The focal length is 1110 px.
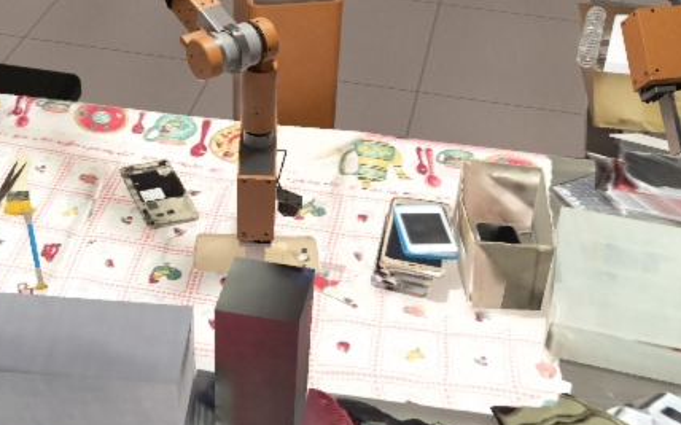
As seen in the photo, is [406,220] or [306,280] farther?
[406,220]

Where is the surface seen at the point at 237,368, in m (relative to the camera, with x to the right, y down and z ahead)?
(-0.103, 0.156, 1.101)

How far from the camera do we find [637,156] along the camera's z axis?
1.564m

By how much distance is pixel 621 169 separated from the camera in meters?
1.530

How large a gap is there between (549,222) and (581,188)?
239 millimetres

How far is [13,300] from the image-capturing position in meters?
1.171

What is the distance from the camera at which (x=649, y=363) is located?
1.261 meters

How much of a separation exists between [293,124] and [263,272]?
0.648 m

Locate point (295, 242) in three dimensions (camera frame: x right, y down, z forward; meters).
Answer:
(-0.059, 0.039, 1.433)

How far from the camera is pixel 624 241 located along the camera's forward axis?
55.06 inches

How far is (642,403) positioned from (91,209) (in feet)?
2.394

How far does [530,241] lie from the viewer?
1.461 meters

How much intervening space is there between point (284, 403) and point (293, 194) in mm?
327

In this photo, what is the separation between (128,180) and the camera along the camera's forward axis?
1511mm

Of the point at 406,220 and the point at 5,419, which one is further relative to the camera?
the point at 406,220

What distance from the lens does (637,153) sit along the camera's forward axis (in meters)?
1.573

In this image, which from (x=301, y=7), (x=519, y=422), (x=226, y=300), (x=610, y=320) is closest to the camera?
(x=226, y=300)
